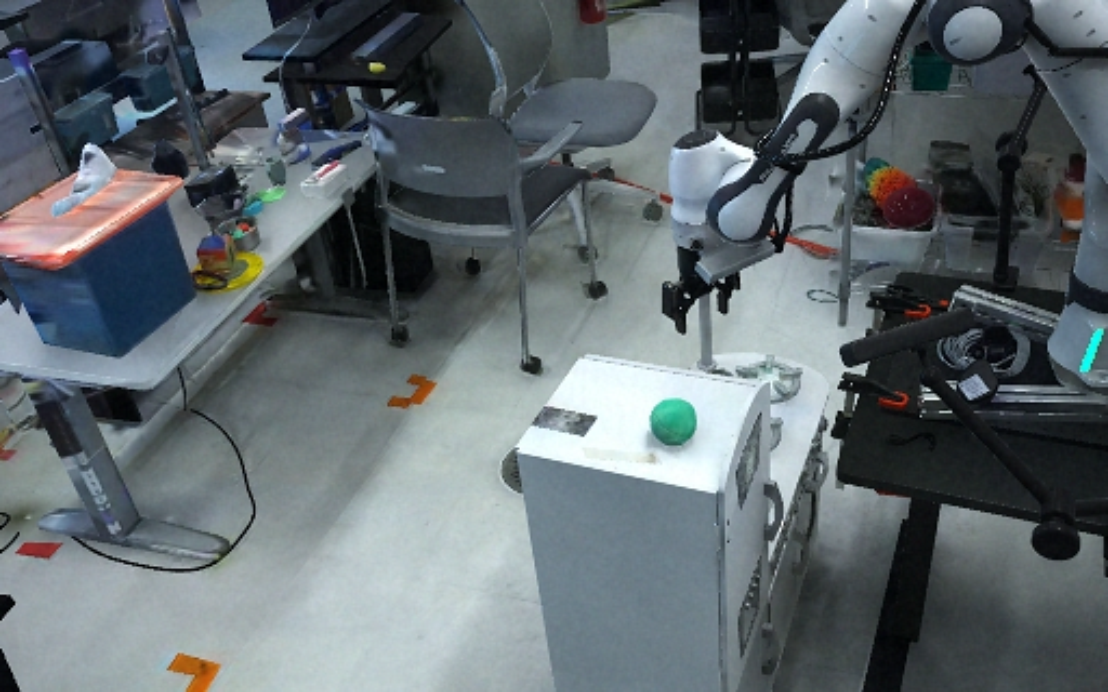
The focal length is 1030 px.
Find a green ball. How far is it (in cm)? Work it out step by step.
Pixel: (680, 429)
Opposite edges: (649, 421), (696, 421)
Span in pixels = 696 - 649 = 47 px
Actual span: about 6.5 cm
Distance = focal length * actual span / span in pixels = 1030 * 6.5 / 47 = 142.4 cm
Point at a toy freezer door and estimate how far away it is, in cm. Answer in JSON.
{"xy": [760, 662], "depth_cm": 182.5}
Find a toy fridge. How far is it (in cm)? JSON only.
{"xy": [754, 453], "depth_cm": 147.7}
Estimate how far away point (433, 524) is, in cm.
254.8
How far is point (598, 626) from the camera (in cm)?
161.8
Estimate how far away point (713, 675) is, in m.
1.570
